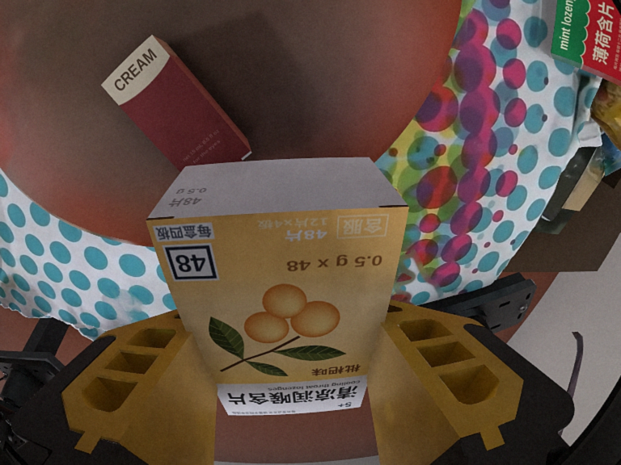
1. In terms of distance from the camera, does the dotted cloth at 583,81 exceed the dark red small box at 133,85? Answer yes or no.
yes
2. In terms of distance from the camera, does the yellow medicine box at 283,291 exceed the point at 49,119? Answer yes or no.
no
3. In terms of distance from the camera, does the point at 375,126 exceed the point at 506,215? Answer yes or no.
no
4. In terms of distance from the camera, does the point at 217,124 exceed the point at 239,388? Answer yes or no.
yes
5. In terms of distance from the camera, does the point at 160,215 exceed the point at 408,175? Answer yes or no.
no
